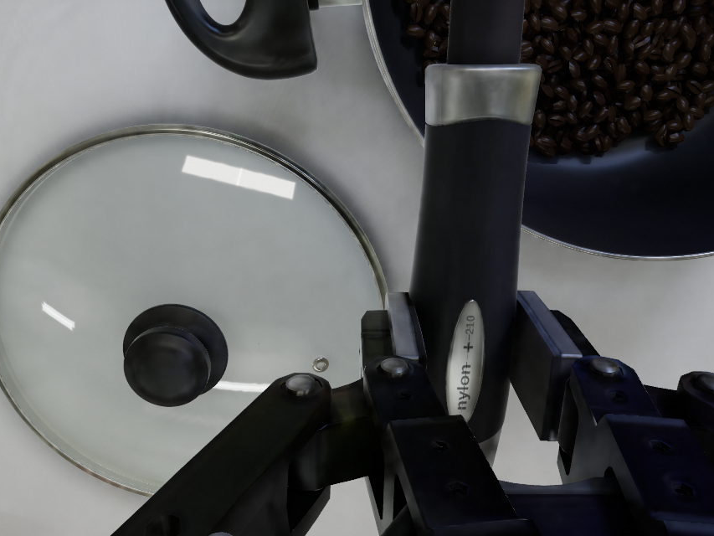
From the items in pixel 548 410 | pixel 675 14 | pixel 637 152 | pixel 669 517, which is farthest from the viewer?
pixel 637 152

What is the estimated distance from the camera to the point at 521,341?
151 millimetres

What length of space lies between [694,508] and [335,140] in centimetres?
28.6

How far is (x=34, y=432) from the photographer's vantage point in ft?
1.27

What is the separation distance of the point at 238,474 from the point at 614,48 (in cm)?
30.3

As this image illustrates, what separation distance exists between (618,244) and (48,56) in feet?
0.99

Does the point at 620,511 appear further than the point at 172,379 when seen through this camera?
No

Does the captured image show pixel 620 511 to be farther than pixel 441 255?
No

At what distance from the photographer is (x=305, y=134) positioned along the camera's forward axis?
0.34m

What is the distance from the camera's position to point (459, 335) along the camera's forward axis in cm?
14.9

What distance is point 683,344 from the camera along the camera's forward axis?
1.273 ft

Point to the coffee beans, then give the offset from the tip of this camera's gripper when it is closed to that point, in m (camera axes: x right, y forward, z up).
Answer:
(680,62), offset (0.139, 0.153, 0.120)

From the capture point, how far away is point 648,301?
0.38 metres

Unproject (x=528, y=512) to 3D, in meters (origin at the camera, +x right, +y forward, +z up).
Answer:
(0.025, 0.089, -0.035)

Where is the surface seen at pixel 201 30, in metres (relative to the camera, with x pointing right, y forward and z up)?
(-0.055, 0.218, 0.084)

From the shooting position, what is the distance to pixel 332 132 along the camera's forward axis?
0.34m

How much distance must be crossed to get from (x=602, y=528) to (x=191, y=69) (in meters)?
0.31

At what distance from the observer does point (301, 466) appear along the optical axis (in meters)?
0.11
